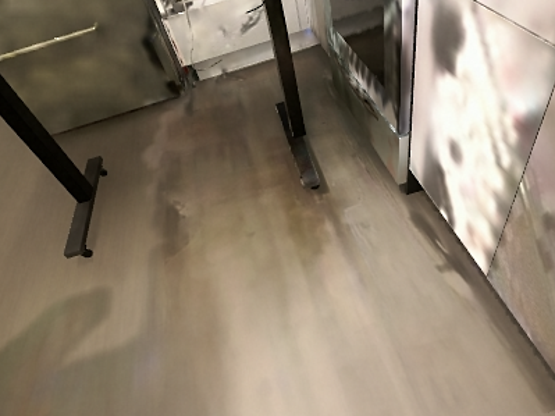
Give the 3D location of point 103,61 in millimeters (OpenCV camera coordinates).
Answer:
(-870, -727, 1950)

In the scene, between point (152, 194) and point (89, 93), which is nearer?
point (152, 194)

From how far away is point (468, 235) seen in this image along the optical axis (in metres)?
0.988

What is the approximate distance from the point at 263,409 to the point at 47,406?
26.17 inches

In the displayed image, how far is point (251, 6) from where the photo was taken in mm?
2060

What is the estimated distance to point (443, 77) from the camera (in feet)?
2.906

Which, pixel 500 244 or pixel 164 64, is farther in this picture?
pixel 164 64

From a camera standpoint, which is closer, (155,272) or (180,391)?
(180,391)

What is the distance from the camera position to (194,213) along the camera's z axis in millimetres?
1554

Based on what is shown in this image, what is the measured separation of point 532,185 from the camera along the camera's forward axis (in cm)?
68.0

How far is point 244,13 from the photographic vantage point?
81.75 inches

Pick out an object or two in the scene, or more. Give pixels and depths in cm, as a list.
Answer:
- oven drawer (376, 120): 135.1 cm

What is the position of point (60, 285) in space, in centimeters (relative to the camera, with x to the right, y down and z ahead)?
(-82.2, 29.9, 144.4)

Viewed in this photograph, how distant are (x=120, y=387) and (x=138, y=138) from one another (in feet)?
4.358

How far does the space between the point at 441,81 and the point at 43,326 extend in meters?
1.468

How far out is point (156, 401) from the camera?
1.058 m

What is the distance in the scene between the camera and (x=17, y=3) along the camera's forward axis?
1720 mm

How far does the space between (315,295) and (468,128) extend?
64.0 cm
